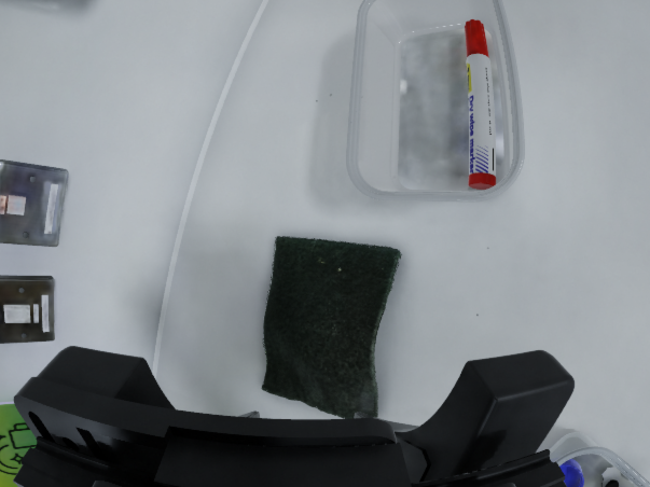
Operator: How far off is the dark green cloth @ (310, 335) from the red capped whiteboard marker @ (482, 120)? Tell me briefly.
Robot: Looks like 198 mm.
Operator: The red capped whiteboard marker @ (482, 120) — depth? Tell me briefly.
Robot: The depth is 180 mm.
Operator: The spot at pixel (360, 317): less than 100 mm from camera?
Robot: No.
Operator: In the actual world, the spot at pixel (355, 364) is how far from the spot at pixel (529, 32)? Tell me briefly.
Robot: Just about 286 mm.
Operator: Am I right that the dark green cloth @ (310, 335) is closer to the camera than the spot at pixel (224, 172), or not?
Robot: Yes.
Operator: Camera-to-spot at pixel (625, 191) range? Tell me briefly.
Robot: About 139 mm.
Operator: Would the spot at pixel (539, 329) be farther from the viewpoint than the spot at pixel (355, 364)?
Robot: No.
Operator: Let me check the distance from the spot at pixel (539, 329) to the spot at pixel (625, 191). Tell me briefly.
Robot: roughly 107 mm
